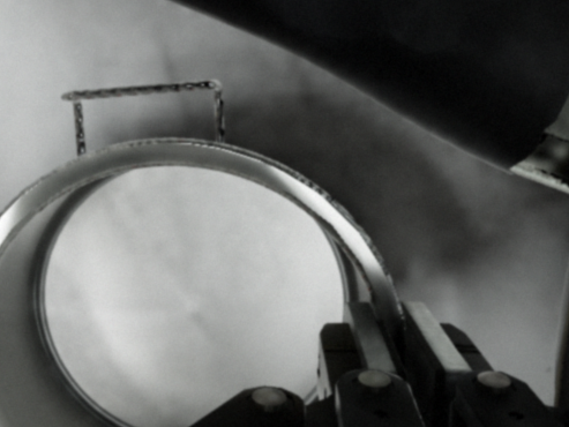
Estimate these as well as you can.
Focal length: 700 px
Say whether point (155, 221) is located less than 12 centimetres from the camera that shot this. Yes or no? No.
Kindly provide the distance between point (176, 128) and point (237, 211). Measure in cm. 2.7
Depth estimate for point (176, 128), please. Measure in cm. 17.8
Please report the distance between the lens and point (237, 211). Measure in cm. 17.8
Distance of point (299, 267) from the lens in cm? 18.2
